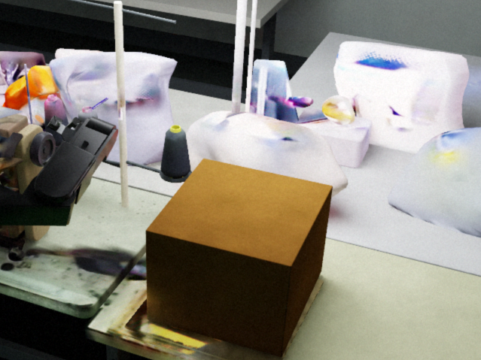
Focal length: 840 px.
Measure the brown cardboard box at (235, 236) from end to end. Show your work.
Actual size ≈ 44.6 cm
Edge pixels: (214, 338), (251, 168)
Size in the image = √((251 − 214)² + (338 − 168)²) = 174 px
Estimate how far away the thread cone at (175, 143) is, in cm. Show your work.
Actual size ≈ 14.7 cm
Edge pixels: (175, 124), (175, 178)
Size in the image = 178 − 124 = 54 px
Depth = focal length × actual size / size in the image = 840 × 14.7 / 54 = 228.7 cm
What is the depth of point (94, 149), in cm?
189.4
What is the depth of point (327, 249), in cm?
234.3
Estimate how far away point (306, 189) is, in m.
2.07
